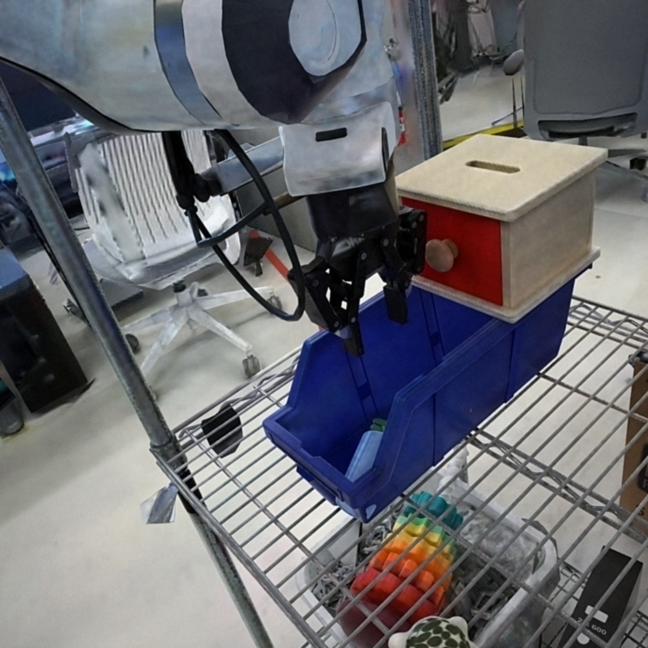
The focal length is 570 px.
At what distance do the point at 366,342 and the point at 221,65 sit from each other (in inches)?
14.78

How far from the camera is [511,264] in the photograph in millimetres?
500

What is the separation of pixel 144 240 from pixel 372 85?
1526 mm

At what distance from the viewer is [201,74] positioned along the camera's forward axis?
291mm

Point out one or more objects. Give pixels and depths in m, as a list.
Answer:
- wooden box (533, 221): 0.499 m

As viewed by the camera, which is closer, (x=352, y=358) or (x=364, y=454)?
(x=364, y=454)

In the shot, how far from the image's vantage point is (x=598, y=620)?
86.9cm

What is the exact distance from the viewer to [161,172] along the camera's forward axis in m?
1.68

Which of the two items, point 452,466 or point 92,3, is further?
point 452,466

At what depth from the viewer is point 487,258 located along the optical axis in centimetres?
51.5

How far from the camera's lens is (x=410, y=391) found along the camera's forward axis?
47.6 centimetres

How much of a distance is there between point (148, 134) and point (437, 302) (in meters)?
1.23

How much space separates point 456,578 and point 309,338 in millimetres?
632

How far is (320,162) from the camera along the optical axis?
35.6cm

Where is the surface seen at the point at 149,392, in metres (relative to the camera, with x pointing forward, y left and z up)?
(0.635, 0.194, -0.076)

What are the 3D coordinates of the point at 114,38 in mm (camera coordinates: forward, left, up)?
(308, 113, 154)

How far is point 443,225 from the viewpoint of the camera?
538 millimetres

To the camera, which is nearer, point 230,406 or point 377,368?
point 377,368
